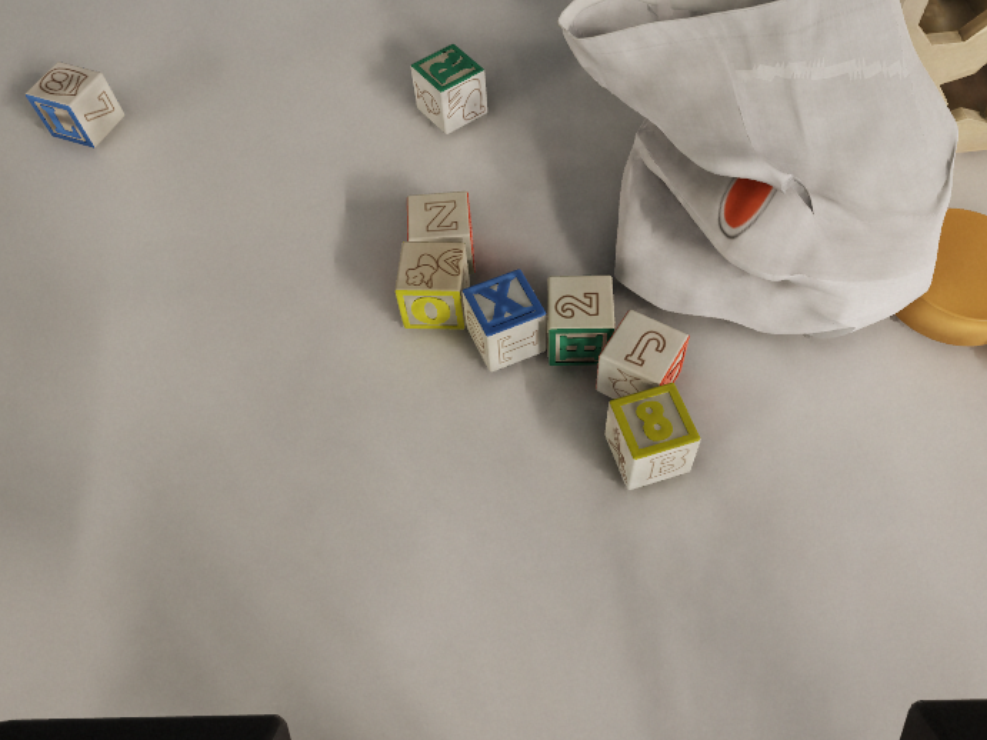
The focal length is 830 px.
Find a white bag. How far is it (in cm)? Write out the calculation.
Pixel: (836, 229)
Edge pixels: (627, 163), (954, 163)
Size in pixels = 954 - 627 = 327 px
True size ~ 14.7 cm
Distance = focal length * true size / size in pixels = 830 * 14.7 / 327 = 37.3 cm
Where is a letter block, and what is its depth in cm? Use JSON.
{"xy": [74, 107], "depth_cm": 45.0}
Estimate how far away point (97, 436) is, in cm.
37.9
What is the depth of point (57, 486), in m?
0.366
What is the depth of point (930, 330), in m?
0.397
